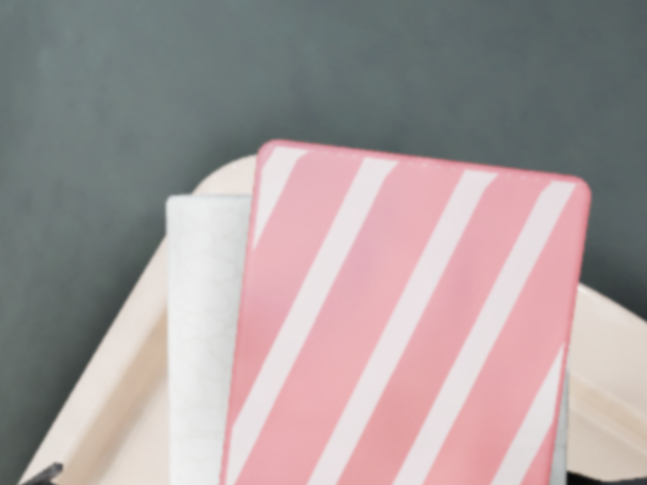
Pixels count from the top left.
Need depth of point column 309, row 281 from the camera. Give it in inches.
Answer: Approximately 3.2 in.
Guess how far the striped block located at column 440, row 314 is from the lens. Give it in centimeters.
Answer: It's about 8.1 cm away.
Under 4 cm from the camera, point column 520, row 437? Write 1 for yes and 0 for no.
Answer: 0
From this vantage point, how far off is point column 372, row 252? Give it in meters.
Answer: Looks like 0.081 m.
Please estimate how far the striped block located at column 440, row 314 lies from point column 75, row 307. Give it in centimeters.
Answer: Approximately 13.3 cm.
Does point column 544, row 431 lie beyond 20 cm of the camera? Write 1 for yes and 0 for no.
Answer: 0
